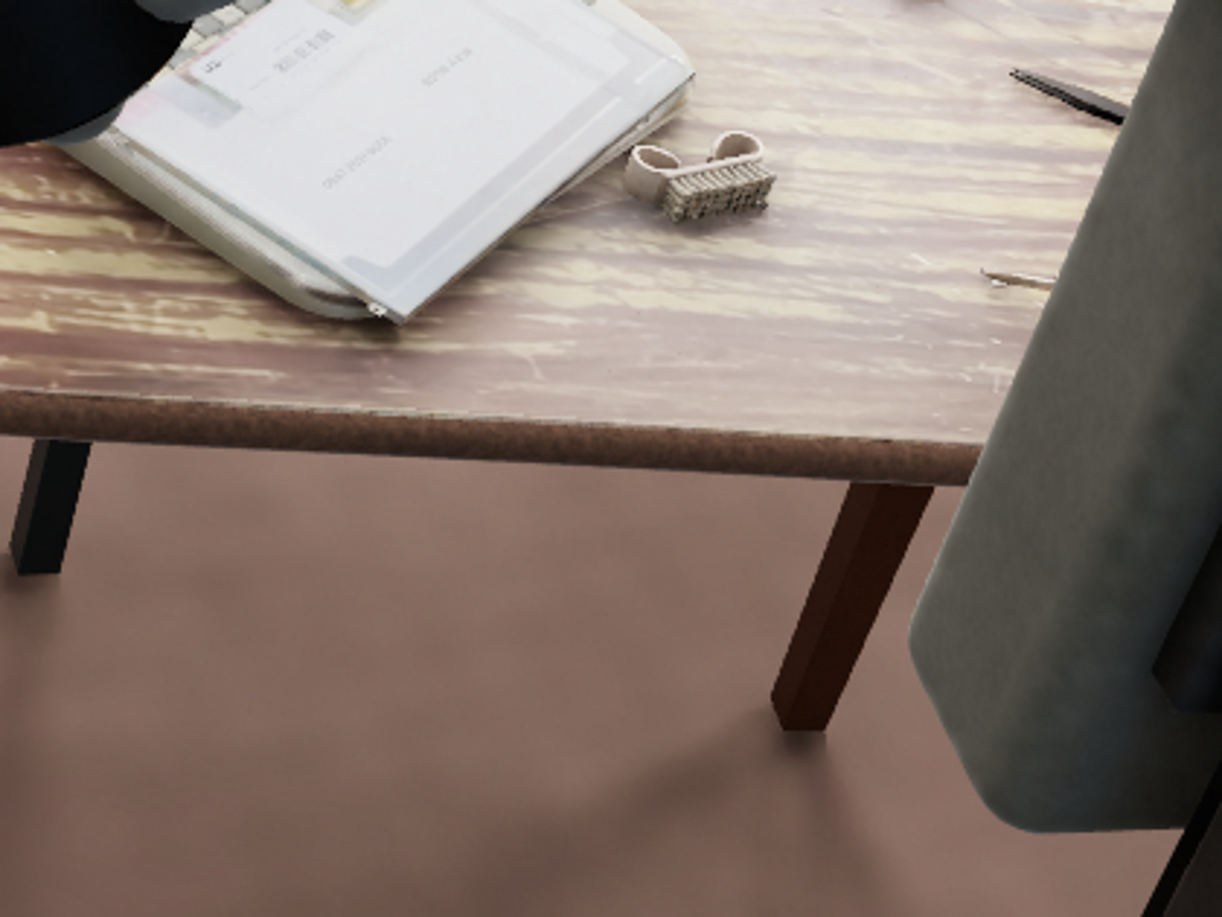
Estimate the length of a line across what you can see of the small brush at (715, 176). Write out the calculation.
True size: about 5.9 cm
Edge pixels: (625, 191), (765, 168)
Size in pixels = sqrt((765 - 625)^2 + (191 - 168)^2) = 142 px
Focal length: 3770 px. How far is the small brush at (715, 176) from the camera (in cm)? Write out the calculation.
Distance = focal length * true size / size in pixels = 3770 * 5.9 / 142 = 156.6 cm
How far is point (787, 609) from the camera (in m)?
2.483
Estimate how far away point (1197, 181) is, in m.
1.019
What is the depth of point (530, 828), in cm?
227.1
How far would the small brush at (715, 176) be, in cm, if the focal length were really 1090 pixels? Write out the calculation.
Distance = focal length * true size / size in pixels = 1090 * 5.9 / 142 = 45.3 cm
